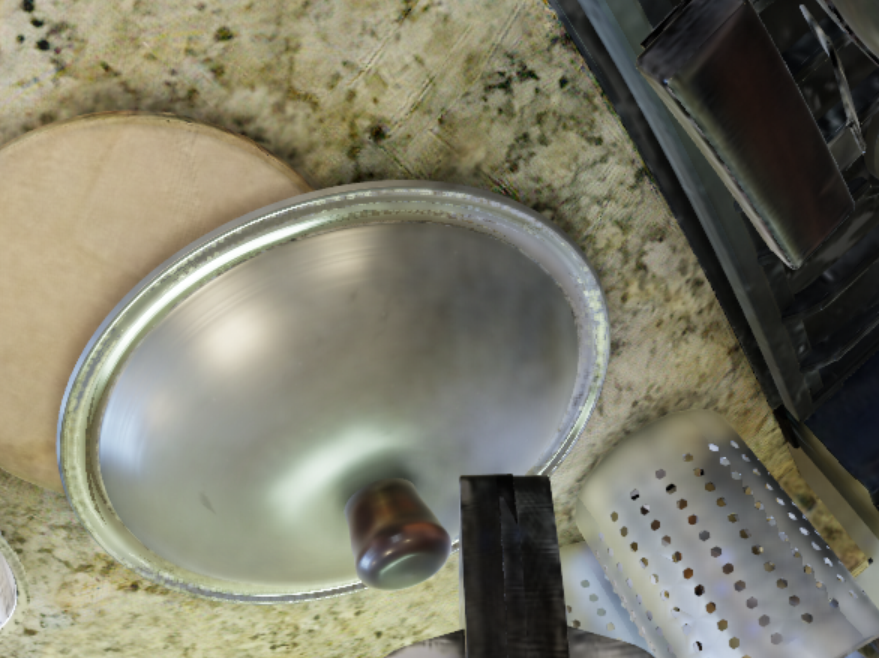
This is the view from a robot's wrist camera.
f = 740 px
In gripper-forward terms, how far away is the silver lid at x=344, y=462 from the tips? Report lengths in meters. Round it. Around 0.13 m to go.
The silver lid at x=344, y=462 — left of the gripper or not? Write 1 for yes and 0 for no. 1
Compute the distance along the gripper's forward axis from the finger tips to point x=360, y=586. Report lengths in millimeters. Estimated 178 mm.
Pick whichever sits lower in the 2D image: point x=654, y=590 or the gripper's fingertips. Point x=654, y=590 is lower in the 2D image.
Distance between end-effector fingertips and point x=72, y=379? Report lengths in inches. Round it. Roughly 8 in.
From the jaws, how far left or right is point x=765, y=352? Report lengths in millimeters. Best guess: 181 mm right.
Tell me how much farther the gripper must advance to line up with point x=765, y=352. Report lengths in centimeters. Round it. I'd say 25 cm.
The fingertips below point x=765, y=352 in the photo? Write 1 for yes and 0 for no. 1.
